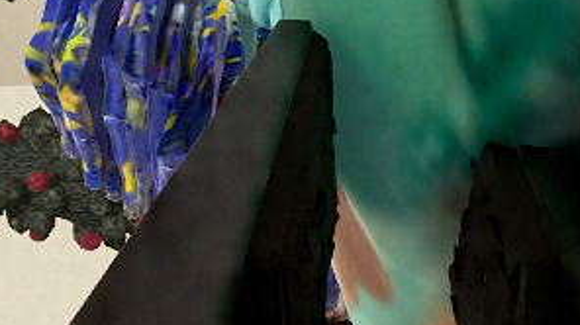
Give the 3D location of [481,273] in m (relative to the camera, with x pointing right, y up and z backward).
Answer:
(0.014, -0.008, -0.047)

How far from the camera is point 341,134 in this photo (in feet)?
0.23

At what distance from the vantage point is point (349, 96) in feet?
0.22

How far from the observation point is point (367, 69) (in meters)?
0.06

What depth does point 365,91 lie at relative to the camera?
0.06m

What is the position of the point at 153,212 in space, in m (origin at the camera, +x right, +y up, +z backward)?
(-0.008, -0.003, -0.040)

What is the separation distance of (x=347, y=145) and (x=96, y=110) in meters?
0.55

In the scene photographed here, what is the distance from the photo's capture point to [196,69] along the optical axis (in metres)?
0.55

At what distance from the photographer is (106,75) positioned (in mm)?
524

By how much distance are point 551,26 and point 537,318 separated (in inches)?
0.68

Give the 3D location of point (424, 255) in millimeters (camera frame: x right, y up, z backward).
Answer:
(14, -10, -68)

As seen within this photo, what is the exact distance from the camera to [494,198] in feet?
0.14

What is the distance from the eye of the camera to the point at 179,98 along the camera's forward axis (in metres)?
0.54

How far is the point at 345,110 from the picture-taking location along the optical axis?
0.07 metres

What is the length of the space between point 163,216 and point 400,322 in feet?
0.21

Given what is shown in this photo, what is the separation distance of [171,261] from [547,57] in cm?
2.5
